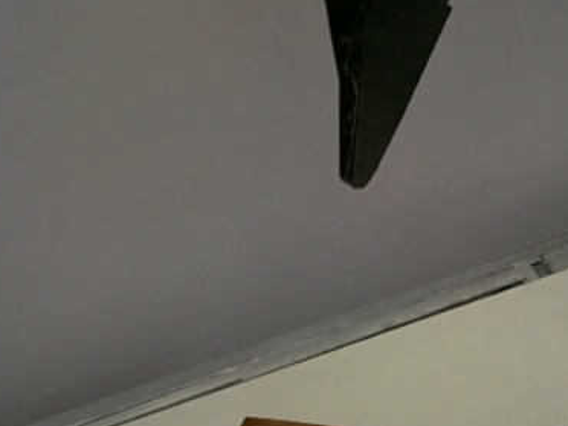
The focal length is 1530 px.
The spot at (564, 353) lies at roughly 855 millimeters from the camera.
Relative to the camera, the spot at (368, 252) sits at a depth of 943 millimeters.
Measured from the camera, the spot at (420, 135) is 896 millimeters away.
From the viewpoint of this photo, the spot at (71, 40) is 779 millimeters away.
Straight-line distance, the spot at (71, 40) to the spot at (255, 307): 236 millimeters.
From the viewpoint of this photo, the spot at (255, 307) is 941 millimeters away.
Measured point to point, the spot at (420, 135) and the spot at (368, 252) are 89 millimeters apart.
